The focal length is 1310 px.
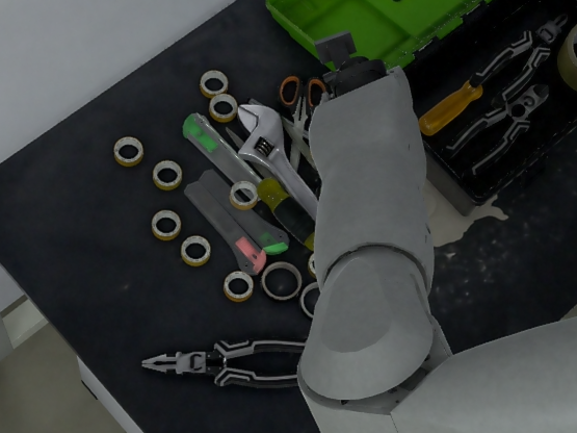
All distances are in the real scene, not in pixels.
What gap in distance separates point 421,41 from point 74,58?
1.479 ft

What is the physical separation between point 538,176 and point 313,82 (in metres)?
0.32

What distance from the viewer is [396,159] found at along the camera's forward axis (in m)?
1.21

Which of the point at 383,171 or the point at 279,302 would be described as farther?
the point at 279,302

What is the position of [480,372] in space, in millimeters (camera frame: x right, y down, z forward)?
(137, 111, 928)

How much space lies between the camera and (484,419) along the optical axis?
917 mm

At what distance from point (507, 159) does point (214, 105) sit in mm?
390

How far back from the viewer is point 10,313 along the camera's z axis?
2298 mm

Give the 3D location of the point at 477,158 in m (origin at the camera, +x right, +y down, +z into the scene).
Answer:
(0.248, -0.076, 1.710)

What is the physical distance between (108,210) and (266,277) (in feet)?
0.70

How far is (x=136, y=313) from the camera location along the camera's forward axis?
159.4cm

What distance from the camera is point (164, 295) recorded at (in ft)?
5.27

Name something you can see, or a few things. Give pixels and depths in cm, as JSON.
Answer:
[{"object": "silver adjustable wrench", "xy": [296, 188], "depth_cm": 165.3}, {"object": "cutter knife", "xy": [263, 230], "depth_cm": 163.7}]

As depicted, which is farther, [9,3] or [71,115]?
[71,115]

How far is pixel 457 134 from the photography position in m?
1.70

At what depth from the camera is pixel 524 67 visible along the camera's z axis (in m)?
1.75

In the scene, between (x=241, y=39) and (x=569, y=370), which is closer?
(x=569, y=370)

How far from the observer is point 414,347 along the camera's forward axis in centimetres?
97.8
